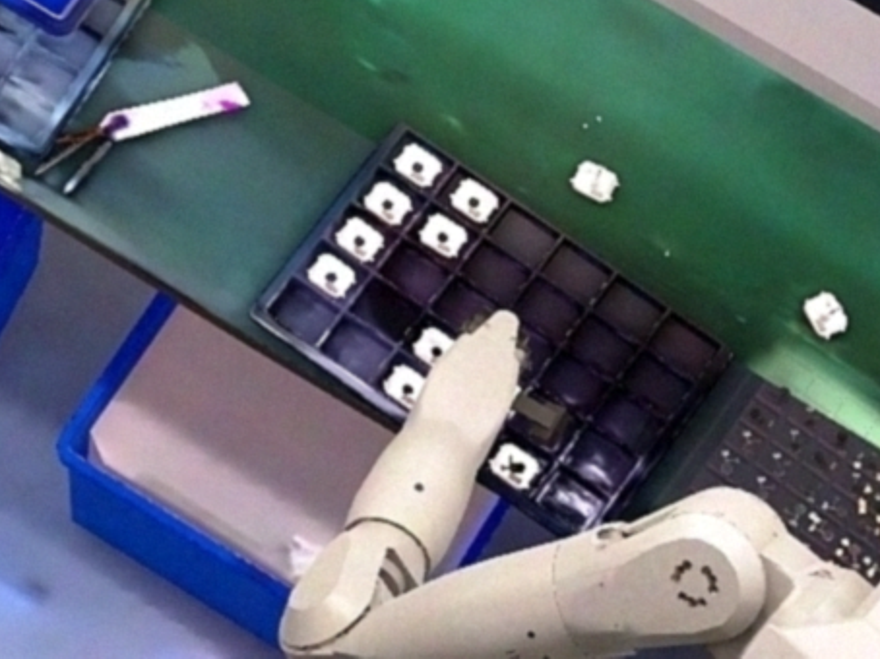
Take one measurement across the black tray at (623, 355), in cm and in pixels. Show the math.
Actual size ≈ 47.4 cm
Edges: (323, 213), (665, 455)
Apparent size = √((665 − 323)² + (455 − 213)²) = 419 px
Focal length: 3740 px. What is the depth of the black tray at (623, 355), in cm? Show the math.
Depth = focal length × actual size / apparent size = 3740 × 47.4 / 419 = 423.1 cm
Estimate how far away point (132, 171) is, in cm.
434.5
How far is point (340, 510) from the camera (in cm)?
466.2
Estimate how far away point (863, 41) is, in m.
2.945
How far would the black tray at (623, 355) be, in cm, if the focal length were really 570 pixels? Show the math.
Depth = focal length × actual size / apparent size = 570 × 47.4 / 419 = 64.5 cm
